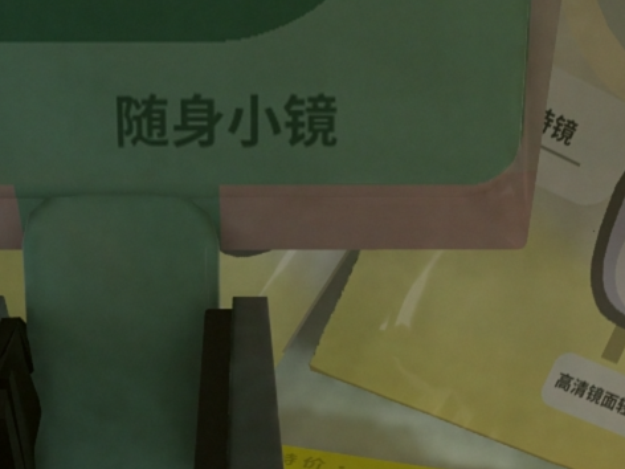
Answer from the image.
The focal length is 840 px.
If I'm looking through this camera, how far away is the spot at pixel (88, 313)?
0.092 m

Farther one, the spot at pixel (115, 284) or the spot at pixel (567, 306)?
The spot at pixel (567, 306)

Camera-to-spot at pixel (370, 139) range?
0.091 m

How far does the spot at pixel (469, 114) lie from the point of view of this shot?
0.091 m

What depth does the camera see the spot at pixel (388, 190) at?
0.092 m

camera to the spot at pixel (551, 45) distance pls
0.094 m

